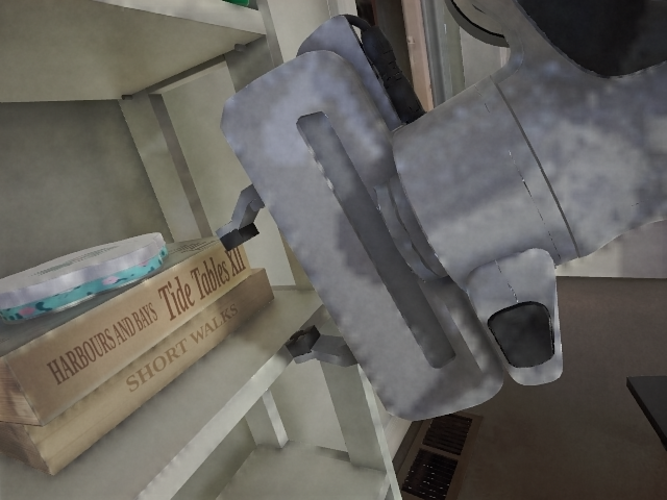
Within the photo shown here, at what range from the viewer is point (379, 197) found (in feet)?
0.566

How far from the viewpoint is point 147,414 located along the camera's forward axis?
23.1cm

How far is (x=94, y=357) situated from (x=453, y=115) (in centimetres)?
21.6

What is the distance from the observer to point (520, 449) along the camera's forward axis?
822mm

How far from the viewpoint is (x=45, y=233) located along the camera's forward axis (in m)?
0.335

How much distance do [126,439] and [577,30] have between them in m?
0.272

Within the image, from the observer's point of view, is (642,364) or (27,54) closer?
(27,54)

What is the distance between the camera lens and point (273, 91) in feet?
0.584

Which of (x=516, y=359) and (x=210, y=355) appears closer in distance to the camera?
(x=516, y=359)

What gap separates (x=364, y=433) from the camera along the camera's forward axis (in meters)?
0.404

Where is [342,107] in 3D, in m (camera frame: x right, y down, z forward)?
(0.004, -0.064, 0.170)

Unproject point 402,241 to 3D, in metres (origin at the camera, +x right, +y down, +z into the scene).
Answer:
(0.031, -0.004, 0.169)

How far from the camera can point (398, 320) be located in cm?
19.6

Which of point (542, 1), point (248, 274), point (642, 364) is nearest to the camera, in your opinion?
point (542, 1)

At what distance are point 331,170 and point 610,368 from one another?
112.7 centimetres

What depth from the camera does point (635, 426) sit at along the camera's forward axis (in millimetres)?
813

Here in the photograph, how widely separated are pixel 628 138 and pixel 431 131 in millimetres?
64

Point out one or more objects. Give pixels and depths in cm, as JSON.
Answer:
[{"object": "tan book", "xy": [30, 385], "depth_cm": 17.6}, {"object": "flower-shaped box", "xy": [136, 247], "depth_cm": 25.2}, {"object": "flower shaped trinket box", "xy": [72, 299], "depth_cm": 22.0}]
